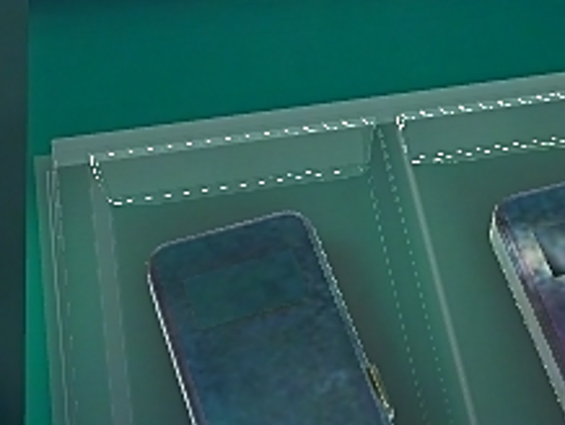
Does the camera see the spot at pixel [511, 234] at a greater distance than the spot at pixel [434, 6]? Write 1 for yes and 0 for no. Answer: 0
What's the camera depth reading for the spot at pixel [161, 53] (centimeters)? Round it. Answer in a sentence. Answer: The depth of the spot at pixel [161, 53] is 45cm.
From where this photo was taken, how far away is the spot at pixel [161, 102] (centimeters)? Round it. Answer in a sentence. Answer: The spot at pixel [161, 102] sits 44cm from the camera.
From where this photo was taken, how far away is the spot at pixel [286, 58] (centimeters)? Round it. Answer in a sentence. Answer: The spot at pixel [286, 58] sits 45cm from the camera.
What depth would a depth sensor at the camera report for the spot at pixel [63, 107] (centimeters)? Round it. Answer in a sentence. Answer: The spot at pixel [63, 107] lies at roughly 44cm from the camera.
